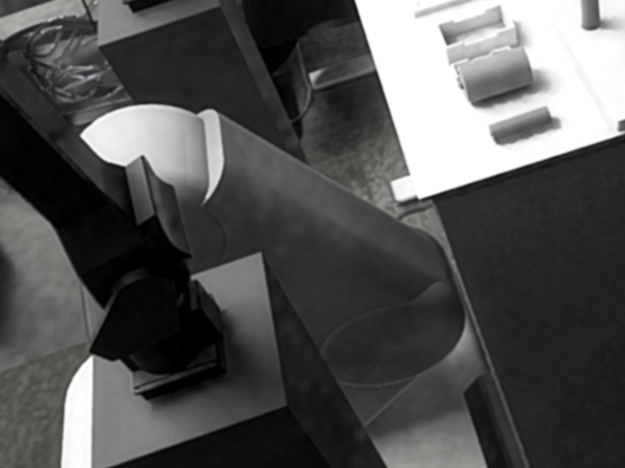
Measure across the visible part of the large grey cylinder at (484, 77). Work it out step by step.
Actual size: about 6.2 cm
Opposite edges: (459, 85), (530, 63)
Apparent size = sqrt((530 - 459)^2 + (85 - 63)^2) = 74 px
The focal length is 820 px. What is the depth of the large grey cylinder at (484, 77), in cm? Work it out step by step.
Distance from the camera = focal length * actual size / apparent size = 820 * 6.2 / 74 = 68.7 cm
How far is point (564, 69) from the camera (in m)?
0.71
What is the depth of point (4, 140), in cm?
41.3
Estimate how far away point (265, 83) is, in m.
1.08
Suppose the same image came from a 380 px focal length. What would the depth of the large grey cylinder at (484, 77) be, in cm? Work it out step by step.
Distance from the camera = focal length * actual size / apparent size = 380 * 6.2 / 74 = 31.8 cm
